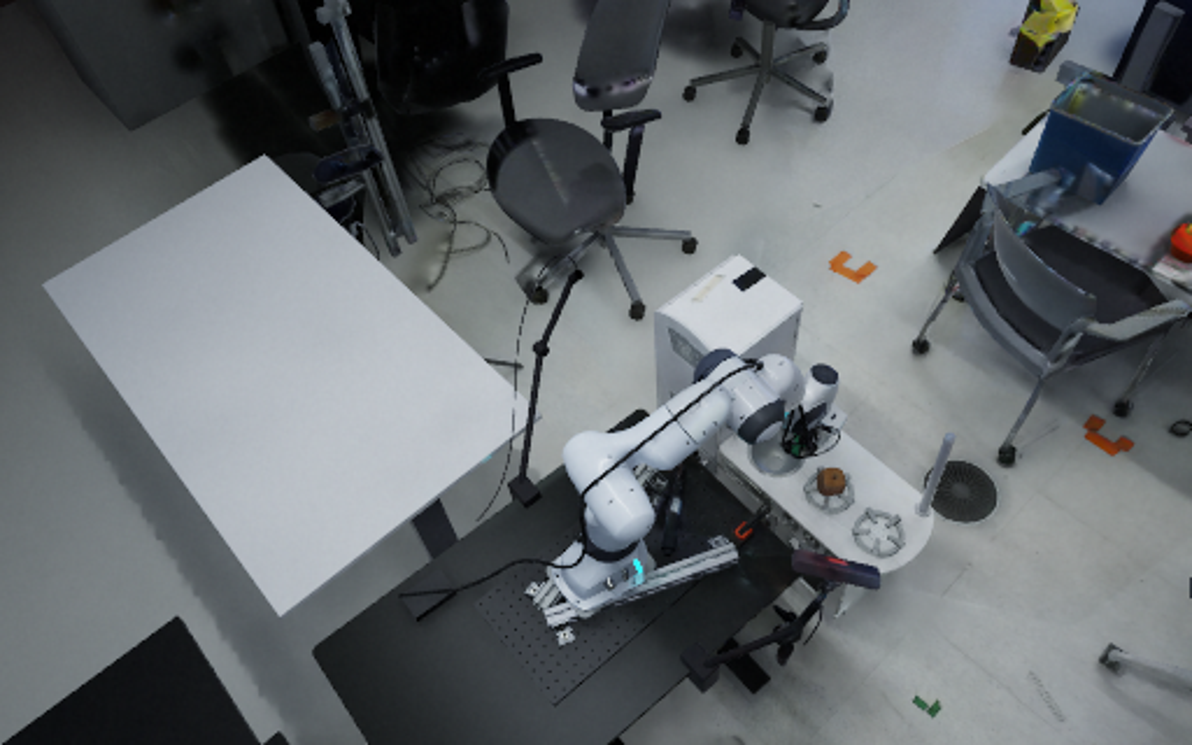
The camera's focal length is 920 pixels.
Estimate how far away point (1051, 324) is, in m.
2.711
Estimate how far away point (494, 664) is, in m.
2.074
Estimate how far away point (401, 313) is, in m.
2.656
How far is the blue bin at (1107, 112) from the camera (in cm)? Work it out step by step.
Physical size ≈ 28.3 cm
Opposite edges: (1050, 113), (1139, 158)
Size in the image = √((1139 − 1050)² + (158 − 113)²) = 100 px
Depth = focal length × physical size / size in the image = 920 × 28.3 / 100 = 260.4 cm
